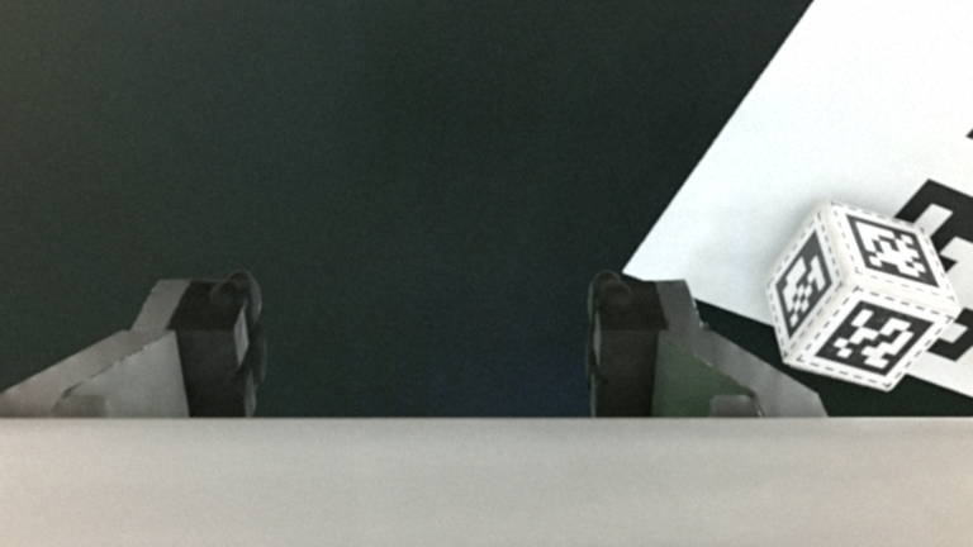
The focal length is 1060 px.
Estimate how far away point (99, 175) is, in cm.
25.8
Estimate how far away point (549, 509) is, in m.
0.102
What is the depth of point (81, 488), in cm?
10.5
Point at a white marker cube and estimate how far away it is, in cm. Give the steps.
Location: (827, 309)
Opposite edges: (769, 270), (948, 324)
Size in the image = √((948 − 769)² + (324 − 270)²) = 187 px
Physical size ≈ 4.5 cm
Distance from the camera = focal length × physical size / size in the image = 1060 × 4.5 / 187 = 25.5 cm
